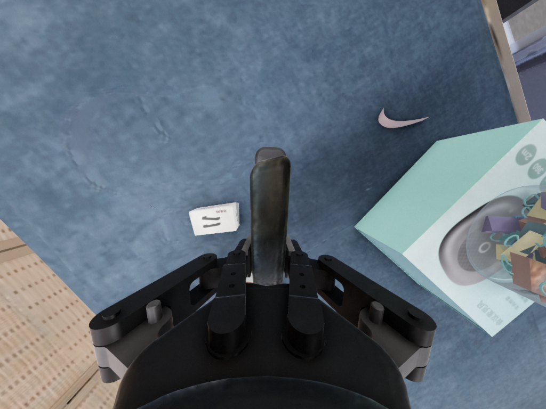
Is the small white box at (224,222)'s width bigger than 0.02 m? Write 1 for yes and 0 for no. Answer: 1
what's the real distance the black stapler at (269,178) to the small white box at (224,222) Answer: 0.15 m.
